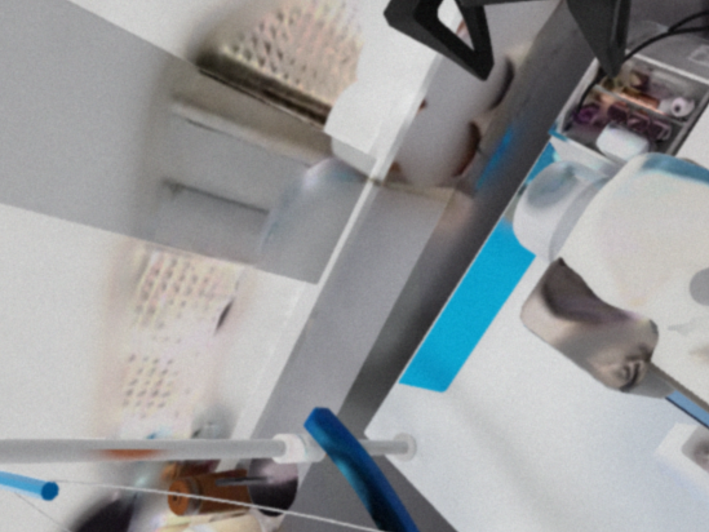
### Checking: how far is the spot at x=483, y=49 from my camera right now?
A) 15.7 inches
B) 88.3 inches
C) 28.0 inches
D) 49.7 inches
A

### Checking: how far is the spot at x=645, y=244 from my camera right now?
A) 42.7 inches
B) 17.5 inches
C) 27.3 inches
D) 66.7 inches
B

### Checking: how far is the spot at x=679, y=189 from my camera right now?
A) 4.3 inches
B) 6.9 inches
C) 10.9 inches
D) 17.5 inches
D

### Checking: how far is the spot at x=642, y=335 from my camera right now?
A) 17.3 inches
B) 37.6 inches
A

